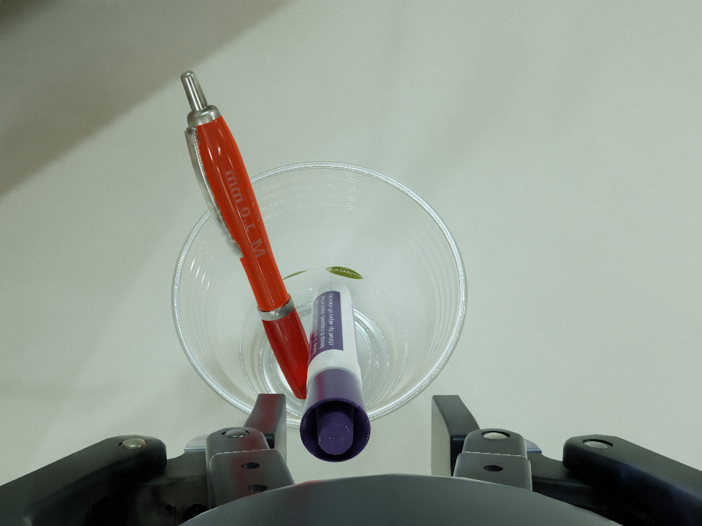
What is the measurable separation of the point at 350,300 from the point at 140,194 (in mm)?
119

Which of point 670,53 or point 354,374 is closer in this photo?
point 354,374

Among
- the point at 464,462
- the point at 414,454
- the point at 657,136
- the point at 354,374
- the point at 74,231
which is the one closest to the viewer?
the point at 464,462

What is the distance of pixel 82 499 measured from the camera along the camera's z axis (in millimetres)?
115

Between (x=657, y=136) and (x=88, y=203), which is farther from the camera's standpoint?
(x=657, y=136)

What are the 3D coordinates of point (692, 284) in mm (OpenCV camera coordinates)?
(149, 9, 310)

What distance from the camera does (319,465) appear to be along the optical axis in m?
0.27

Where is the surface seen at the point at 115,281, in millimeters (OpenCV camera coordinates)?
(-103, 8, 307)

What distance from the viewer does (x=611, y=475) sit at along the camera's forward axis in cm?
12.6

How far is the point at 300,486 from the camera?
0.05 meters

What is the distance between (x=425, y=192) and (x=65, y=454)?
0.19 m

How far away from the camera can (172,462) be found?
0.14 meters

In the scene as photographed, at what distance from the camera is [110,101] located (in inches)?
13.85

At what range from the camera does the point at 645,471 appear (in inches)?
4.76

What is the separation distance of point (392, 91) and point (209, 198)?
163 mm

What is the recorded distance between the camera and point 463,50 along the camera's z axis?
0.37 metres

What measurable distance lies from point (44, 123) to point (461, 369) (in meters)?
0.23
